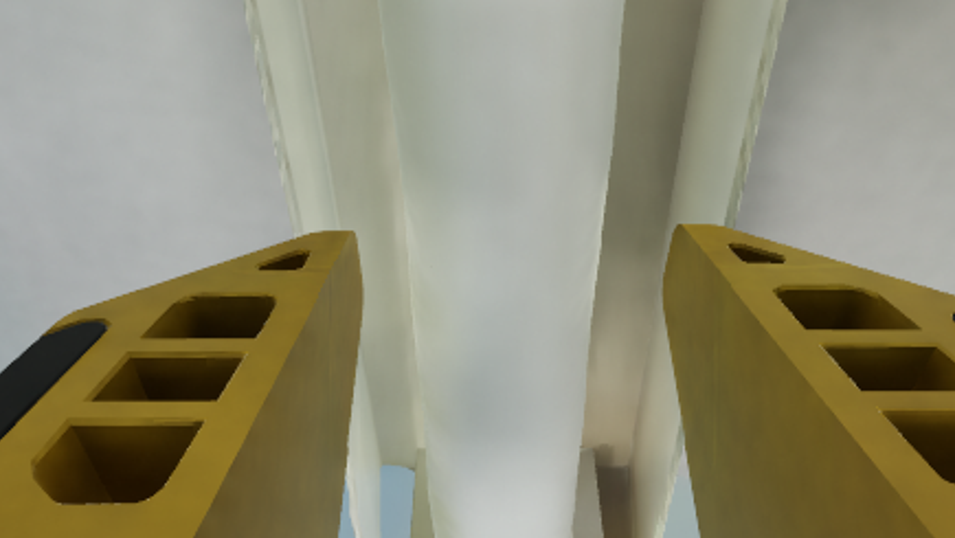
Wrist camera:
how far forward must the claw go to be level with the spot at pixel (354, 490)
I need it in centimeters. 2.6 centimeters along the approach axis.
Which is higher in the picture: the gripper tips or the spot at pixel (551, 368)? In the picture, the gripper tips appear higher than the spot at pixel (551, 368).
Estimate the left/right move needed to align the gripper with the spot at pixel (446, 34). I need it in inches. 0.4 inches left.
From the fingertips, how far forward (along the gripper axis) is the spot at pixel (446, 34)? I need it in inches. The spot at pixel (446, 34) is 1.2 inches ahead.
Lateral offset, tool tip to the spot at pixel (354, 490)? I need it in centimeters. Approximately 3.5 centimeters left.
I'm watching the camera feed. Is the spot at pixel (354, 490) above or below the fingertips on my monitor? In the image, the spot at pixel (354, 490) is below the fingertips.
